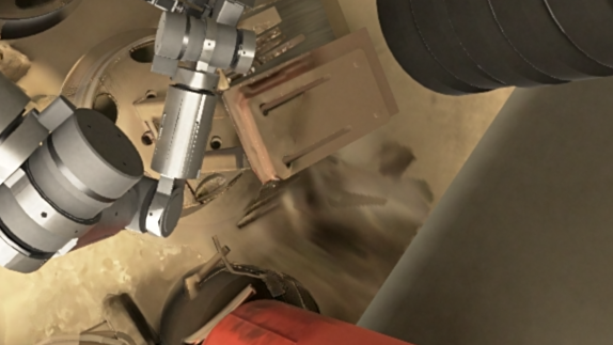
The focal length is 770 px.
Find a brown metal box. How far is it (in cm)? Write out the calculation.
Location: (348, 88)
Endpoints: (299, 74), (334, 151)
Size in pixels = sqrt((334 - 299)^2 + (151 - 74)^2) = 85 px
Real size: about 18.1 cm
Distance from the camera = focal length * real size / size in pixels = 770 * 18.1 / 85 = 164.0 cm
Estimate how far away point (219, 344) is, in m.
1.931
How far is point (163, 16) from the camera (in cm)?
98.5
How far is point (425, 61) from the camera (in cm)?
294.0
